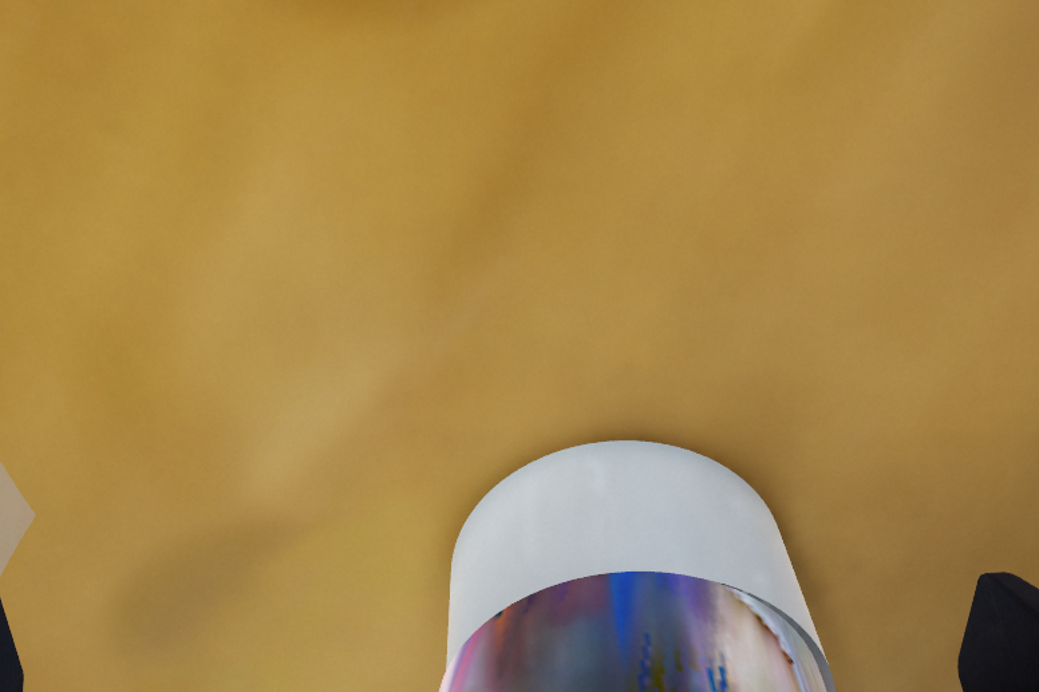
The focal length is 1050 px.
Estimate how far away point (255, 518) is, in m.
0.263
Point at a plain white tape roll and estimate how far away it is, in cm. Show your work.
Position in the image: (521, 536)
Edges: (454, 550), (793, 569)
Size in pixels = √((793 − 454)² + (569 − 550)²) = 340 px
Physical size ≈ 7.9 cm
Depth = focal length × physical size ÷ size in pixels = 1050 × 7.9 ÷ 340 = 24.4 cm
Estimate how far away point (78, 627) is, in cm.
27.9
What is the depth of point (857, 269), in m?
0.231
